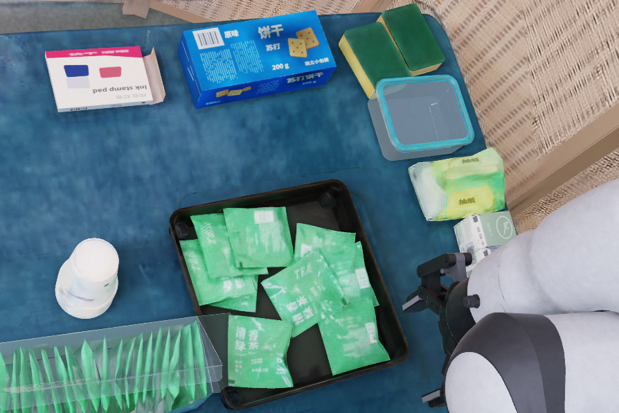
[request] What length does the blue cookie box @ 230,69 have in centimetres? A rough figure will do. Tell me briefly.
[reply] The longest measurement of the blue cookie box @ 230,69 is around 22 centimeters.
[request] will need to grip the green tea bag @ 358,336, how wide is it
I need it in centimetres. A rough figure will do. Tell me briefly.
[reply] The green tea bag @ 358,336 is roughly 8 centimeters across.
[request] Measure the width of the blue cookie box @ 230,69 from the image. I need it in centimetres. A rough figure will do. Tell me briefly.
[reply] The blue cookie box @ 230,69 is roughly 11 centimeters across.
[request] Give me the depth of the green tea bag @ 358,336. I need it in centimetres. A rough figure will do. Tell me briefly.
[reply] The green tea bag @ 358,336 has a depth from the camera of 116 centimeters.
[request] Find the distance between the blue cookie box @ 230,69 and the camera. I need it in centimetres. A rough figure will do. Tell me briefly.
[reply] The distance between the lens and the blue cookie box @ 230,69 is 118 centimeters.
